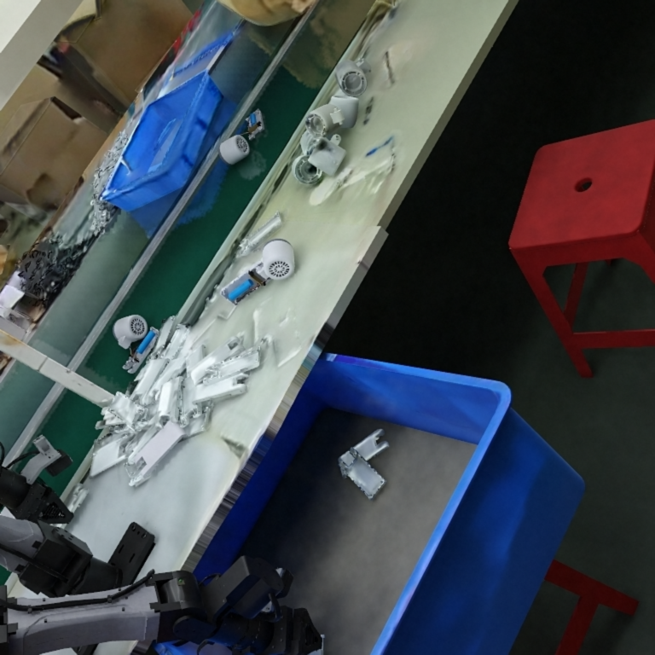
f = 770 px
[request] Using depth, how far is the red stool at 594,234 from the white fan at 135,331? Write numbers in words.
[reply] Three feet.
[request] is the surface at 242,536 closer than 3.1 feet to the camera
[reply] No.
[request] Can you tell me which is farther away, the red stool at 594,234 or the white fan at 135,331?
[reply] The white fan.
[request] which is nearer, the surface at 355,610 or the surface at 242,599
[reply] The surface at 242,599.
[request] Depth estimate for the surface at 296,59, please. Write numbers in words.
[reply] Six feet.
